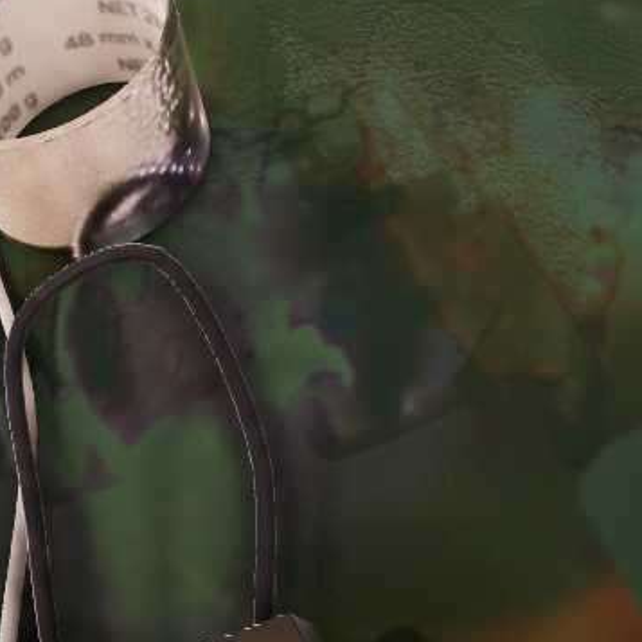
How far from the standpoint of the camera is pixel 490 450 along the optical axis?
18.5 cm

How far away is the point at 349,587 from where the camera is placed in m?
0.17

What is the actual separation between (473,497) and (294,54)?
0.596 ft

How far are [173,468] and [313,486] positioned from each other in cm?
3.9

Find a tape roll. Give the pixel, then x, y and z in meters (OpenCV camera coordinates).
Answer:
(87,33), at (-0.091, -0.106, 0.241)

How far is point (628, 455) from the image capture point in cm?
18.0

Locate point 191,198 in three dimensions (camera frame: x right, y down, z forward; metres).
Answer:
(-0.044, -0.041, 0.234)

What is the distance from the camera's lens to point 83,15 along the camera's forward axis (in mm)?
233

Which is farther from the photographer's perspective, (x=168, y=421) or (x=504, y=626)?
(x=168, y=421)

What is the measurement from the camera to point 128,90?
184 mm

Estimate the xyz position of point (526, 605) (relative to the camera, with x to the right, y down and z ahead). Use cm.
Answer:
(5.0, 7.4, 16.5)

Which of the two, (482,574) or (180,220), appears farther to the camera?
(180,220)

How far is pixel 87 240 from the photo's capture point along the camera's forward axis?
0.22m

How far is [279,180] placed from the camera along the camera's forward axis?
0.23 metres

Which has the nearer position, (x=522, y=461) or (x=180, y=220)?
(x=522, y=461)

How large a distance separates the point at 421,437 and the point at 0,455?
0.12 meters

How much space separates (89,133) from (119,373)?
7.0 cm

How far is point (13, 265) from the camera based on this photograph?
0.743ft
